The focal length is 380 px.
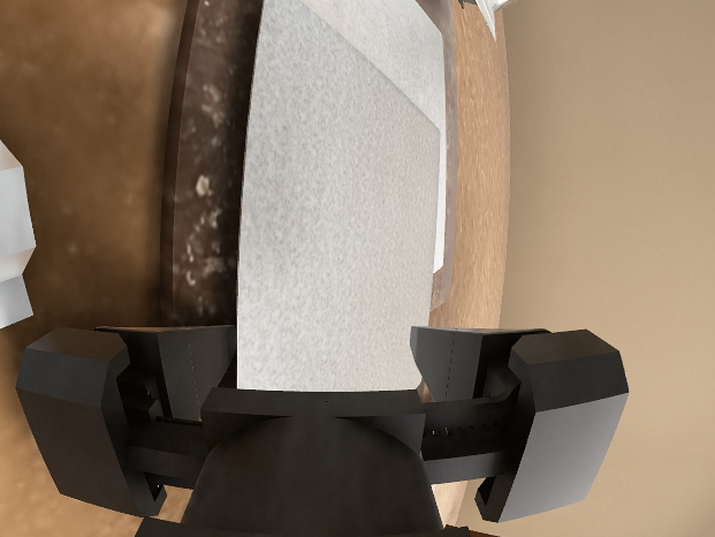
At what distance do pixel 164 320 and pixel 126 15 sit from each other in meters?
0.13

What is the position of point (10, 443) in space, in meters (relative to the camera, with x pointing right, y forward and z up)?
(-0.125, 0.088, -0.067)

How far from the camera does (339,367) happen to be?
252mm

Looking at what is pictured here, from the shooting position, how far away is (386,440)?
0.242ft

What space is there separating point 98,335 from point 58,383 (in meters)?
0.02

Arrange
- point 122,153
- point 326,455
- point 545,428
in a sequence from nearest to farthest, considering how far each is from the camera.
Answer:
point 326,455 < point 545,428 < point 122,153

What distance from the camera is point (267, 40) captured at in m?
0.15

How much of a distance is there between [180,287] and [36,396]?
0.266 feet

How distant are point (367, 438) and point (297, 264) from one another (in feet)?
0.44

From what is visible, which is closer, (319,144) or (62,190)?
(62,190)

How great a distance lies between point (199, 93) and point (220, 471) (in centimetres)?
14.7

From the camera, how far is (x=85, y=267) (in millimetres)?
118

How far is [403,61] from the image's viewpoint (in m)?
0.31

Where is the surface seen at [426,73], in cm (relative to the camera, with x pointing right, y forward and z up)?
(7.8, 37.2, 21.1)

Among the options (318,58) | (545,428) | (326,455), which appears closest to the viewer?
(326,455)

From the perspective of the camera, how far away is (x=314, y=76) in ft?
0.62

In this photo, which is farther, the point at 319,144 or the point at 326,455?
the point at 319,144

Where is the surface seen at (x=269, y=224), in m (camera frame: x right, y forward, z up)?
(-0.041, 0.173, 0.021)

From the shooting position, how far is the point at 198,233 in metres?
0.16

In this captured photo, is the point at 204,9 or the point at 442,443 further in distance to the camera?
the point at 204,9

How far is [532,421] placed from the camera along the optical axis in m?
0.09

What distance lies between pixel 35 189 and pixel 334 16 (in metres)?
0.20

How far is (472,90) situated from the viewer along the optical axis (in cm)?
76.5
